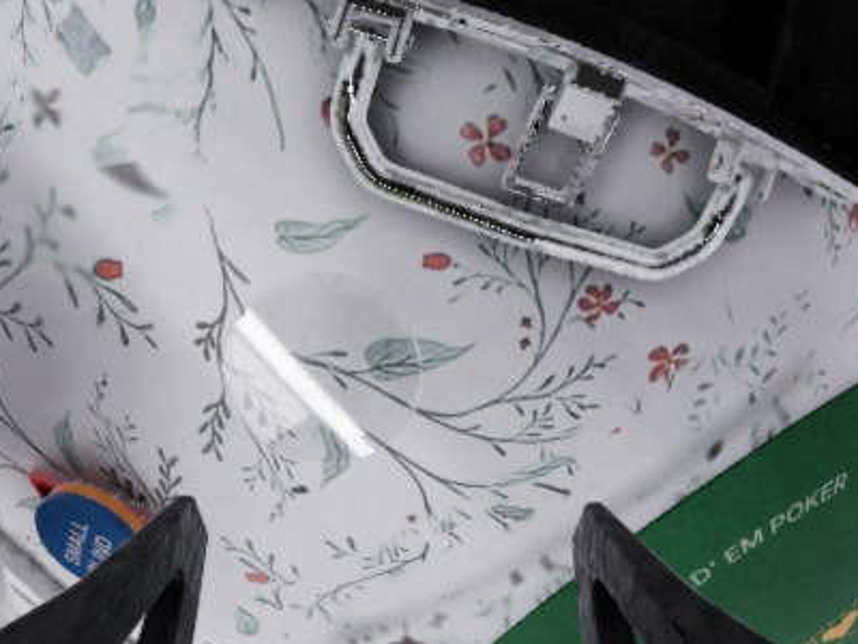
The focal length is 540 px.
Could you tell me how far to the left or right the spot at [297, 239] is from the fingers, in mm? left 26
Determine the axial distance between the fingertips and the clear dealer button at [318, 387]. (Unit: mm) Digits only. 51
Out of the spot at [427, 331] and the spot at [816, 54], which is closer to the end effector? spot at [427, 331]
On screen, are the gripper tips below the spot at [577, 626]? no
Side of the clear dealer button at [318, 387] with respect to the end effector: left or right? left
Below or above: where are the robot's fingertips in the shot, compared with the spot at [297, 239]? below
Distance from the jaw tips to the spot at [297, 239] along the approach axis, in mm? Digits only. 70
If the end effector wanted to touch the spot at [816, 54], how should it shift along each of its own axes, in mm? right 132, up 92, forward 77
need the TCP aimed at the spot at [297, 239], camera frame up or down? up
